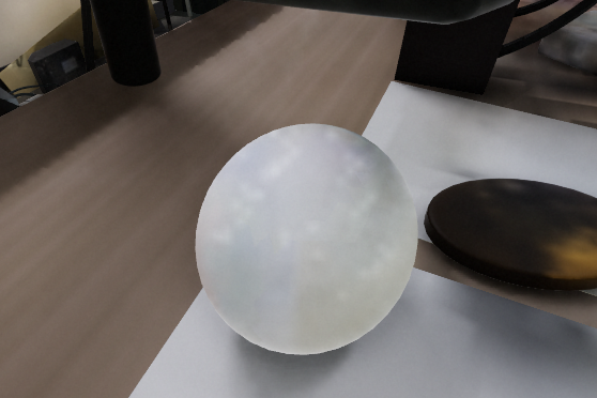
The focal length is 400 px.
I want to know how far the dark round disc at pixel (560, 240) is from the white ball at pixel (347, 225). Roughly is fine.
10 centimetres
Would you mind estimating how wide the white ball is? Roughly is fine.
6 centimetres
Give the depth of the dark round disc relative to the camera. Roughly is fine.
15 centimetres
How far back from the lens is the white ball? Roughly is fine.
10 centimetres
